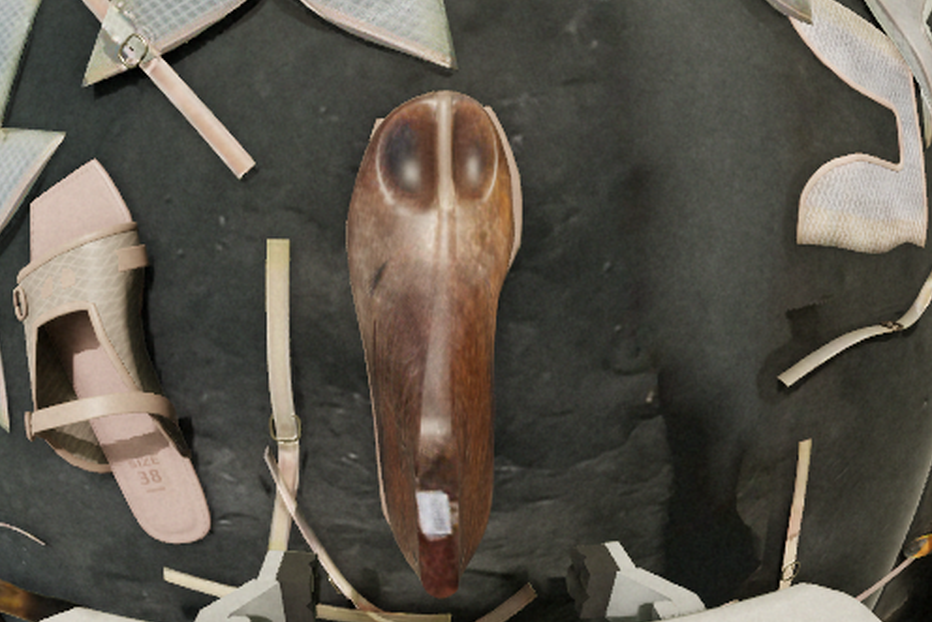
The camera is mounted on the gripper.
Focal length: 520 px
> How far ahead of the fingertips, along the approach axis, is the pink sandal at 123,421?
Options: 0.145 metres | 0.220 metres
0.145 metres
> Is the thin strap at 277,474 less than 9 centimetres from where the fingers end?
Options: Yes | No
No
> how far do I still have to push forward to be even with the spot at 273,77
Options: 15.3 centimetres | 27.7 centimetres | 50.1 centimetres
15.3 centimetres
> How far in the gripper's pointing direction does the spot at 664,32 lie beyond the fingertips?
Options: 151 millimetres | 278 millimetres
151 millimetres
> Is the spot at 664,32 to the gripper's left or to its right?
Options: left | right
right
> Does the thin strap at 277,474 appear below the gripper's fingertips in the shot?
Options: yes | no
no
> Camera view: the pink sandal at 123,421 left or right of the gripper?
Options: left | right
left
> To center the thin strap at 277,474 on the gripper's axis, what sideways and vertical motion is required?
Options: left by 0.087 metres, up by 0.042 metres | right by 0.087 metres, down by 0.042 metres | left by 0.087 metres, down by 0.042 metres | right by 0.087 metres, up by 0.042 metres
left by 0.087 metres, down by 0.042 metres
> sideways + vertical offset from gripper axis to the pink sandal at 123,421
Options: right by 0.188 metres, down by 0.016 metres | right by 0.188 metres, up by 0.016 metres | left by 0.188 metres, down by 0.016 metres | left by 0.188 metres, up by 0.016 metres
left by 0.188 metres, down by 0.016 metres
